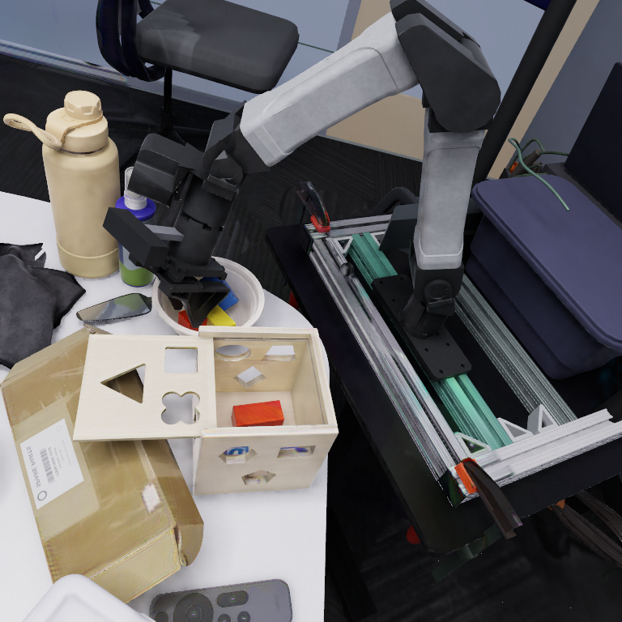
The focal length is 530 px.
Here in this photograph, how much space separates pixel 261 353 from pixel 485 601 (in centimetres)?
109.4

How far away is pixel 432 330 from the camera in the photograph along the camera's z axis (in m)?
0.780

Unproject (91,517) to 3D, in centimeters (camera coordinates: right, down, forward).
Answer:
(-21.1, 19.9, 50.7)

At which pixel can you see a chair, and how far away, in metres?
[249, 42], 1.785 metres

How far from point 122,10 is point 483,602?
192.5 cm

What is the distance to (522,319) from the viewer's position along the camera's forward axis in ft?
2.856

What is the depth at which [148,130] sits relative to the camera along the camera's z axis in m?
2.156

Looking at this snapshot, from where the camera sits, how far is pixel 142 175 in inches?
23.41

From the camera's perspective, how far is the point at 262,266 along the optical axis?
1953 millimetres

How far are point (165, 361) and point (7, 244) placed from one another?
0.299m

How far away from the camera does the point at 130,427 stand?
0.509m

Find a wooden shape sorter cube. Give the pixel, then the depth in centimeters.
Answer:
(299, 372), 67.0 centimeters

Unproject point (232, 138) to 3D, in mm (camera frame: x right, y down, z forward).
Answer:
(-83, -183, 560)

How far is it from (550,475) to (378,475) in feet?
2.666

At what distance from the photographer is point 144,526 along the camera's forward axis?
497mm

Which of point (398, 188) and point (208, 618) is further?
point (398, 188)

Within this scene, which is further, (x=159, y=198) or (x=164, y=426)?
(x=159, y=198)

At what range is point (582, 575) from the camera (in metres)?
1.434

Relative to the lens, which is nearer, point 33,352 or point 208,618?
point 208,618
